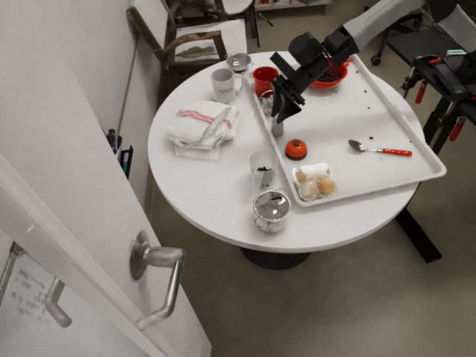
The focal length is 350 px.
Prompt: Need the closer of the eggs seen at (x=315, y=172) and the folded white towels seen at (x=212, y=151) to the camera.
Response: eggs

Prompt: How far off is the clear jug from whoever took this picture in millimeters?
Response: 1030

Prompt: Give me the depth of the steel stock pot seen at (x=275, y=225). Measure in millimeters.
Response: 900

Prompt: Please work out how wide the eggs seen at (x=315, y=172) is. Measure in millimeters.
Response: 103

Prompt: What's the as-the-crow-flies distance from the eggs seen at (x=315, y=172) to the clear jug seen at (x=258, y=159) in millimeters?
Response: 175

